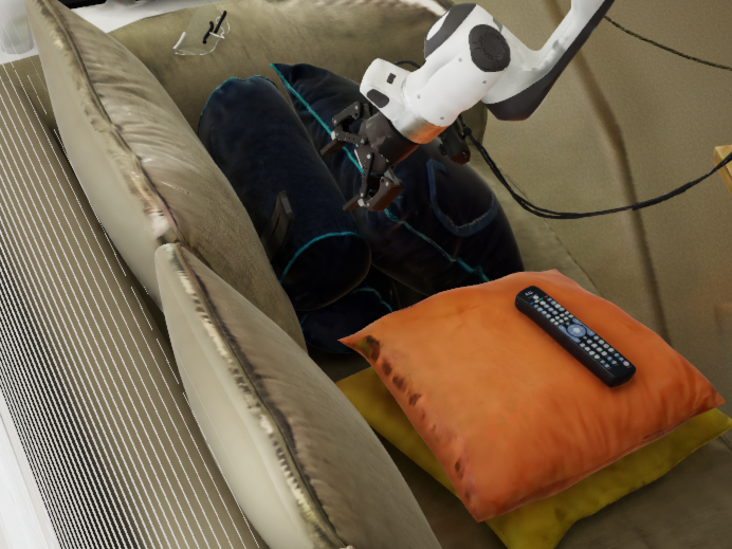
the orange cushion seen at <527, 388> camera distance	253cm.
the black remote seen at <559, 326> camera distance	259cm.
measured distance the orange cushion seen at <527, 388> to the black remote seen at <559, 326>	12cm.
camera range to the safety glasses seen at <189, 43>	311cm.
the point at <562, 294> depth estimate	269cm.
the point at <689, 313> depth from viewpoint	372cm.
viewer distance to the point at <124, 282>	262cm.
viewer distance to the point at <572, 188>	405cm.
